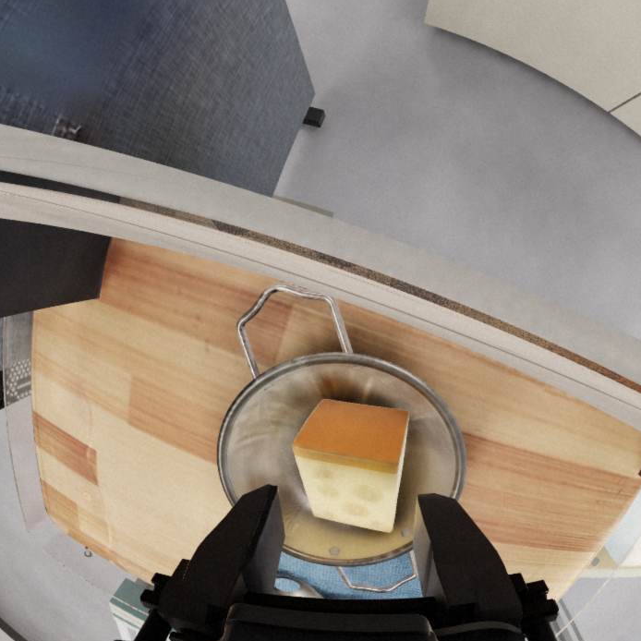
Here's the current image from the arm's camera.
Using depth, how far is the cheese wedge @ (368, 473) from point (432, 464)? Tell me briefly. Answer: Straight-line distance, the cheese wedge @ (368, 473) to point (432, 464): 1.5 in.
What depth does the camera see the cheese wedge @ (368, 473) at? Tell me briefly. Answer: The distance between the lens and the cheese wedge @ (368, 473) is 4.3 in.
I need to know: is point (522, 193) over 54 in from the camera? Answer: No
Find which of point (433, 81) and point (385, 539) lies farther from the camera. Tell me briefly. Answer: Comparing point (433, 81) with point (385, 539), the object at greater depth is point (433, 81).
Given point (352, 354) and point (617, 272), return the one closer to the camera. Tell me briefly. Answer: Of point (352, 354) and point (617, 272), the shallower in depth is point (352, 354).
Looking at this photo, what's the depth of point (432, 464)? Tell me briefly. Answer: From where the picture was taken, point (432, 464) is about 5.2 in away.
is the camera less than 40 in away from point (619, 309) Answer: Yes
How far apart, point to point, are point (385, 539) and point (433, 81)? Tell me briefly. Answer: The distance separating point (385, 539) and point (433, 81) is roughly 29.7 in.
